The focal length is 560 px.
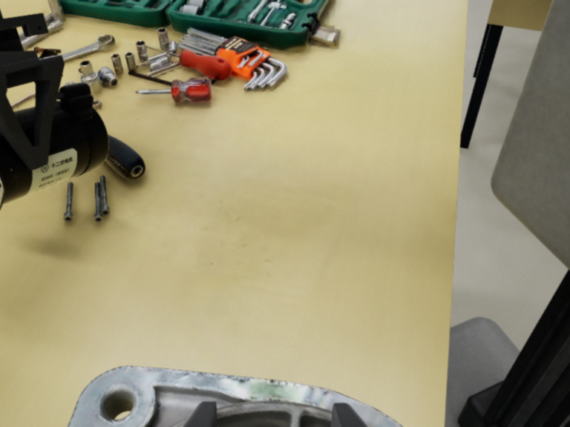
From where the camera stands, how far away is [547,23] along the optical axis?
0.351m

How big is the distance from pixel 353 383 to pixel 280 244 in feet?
0.462

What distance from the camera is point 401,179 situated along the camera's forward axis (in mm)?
544

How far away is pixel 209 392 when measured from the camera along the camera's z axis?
12.9cm

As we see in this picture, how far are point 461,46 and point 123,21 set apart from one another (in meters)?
0.451

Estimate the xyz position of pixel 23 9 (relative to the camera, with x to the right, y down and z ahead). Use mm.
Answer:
(-378, -296, 800)

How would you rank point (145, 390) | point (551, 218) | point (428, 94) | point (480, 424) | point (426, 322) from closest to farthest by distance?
point (145, 390), point (551, 218), point (426, 322), point (428, 94), point (480, 424)

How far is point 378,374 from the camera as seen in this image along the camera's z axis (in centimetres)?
40.4

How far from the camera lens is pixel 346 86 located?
0.653m

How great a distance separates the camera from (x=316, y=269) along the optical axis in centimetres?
47.0

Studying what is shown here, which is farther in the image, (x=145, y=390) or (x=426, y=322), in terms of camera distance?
(x=426, y=322)

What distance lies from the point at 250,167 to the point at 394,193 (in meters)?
0.144

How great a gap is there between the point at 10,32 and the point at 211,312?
256 millimetres

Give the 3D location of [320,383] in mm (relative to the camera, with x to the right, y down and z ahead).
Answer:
(25, 122, 400)

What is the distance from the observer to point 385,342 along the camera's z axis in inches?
16.60

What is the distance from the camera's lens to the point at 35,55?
0.372m

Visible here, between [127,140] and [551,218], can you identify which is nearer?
[551,218]

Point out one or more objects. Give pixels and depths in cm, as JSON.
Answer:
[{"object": "small red handled screwdriver", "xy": [192, 93], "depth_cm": 61.9}, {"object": "black handled socket driver", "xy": [131, 161], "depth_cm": 53.1}]
